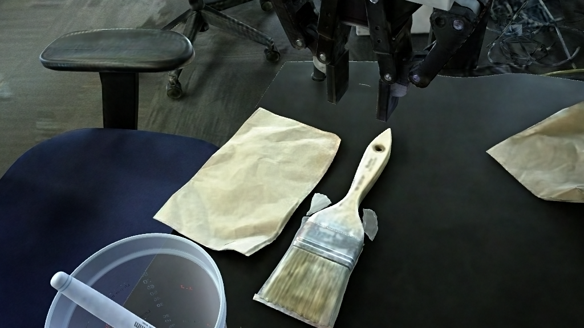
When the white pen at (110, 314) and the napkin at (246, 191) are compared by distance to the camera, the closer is the white pen.
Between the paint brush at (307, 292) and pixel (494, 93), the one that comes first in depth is the paint brush at (307, 292).
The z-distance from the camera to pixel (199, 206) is 43 cm.
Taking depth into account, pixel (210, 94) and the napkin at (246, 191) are 130 cm apart.
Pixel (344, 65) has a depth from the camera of 35 cm.
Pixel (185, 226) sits 41 cm from the camera.
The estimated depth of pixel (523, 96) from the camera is 50 cm.
